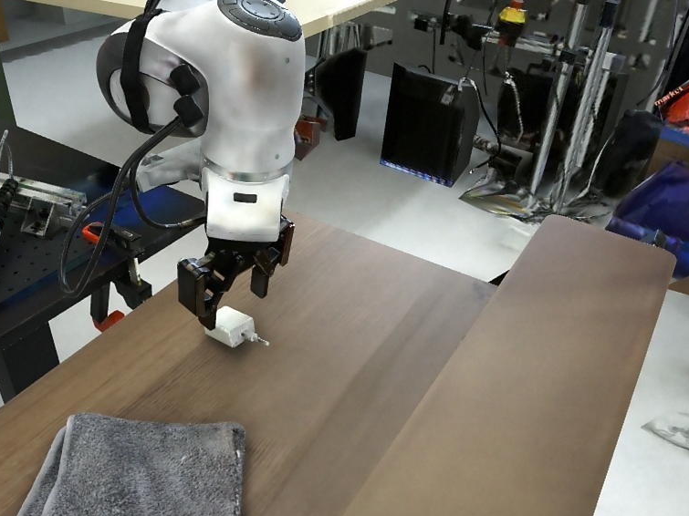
(1) How much distance lies between the white charger at pixel (234,331) and pixel (410,241), point to point?
(a) 132.3 inches
(b) 61.9 inches
Solution: (b)
(2) Tell me the distance between the camera and pixel (99,201).
(a) 24.5 inches
(b) 35.0 inches
Solution: (a)
(3) closer one? the white charger at pixel (234,331) / pixel (648,485)
(a) pixel (648,485)
(b) the white charger at pixel (234,331)
Solution: (b)
(4) Which one is deeper in the image, pixel (566,311) or pixel (410,241)?
(a) pixel (410,241)
(b) pixel (566,311)
Solution: (a)
(5) What's the range from the camera to pixel (493,489)?
(a) 26.8 inches
(b) 19.1 inches
(c) 13.6 inches
(d) 37.6 inches
Solution: (b)
(6) What is the direct line distance between pixel (286,77) and pixel (99,201)?
(a) 18.8 inches
(b) 12.8 inches
(c) 8.7 inches
Solution: (c)
(7) Report the depth value at pixel (286,77).
(a) 21.4 inches
(b) 45.2 inches
Solution: (a)
(8) How far is pixel (511,490) from me, looking through this camera?
(a) 37.3 inches
(b) 9.8 inches
(c) 19.2 inches
(d) 5.1 inches
Solution: (c)
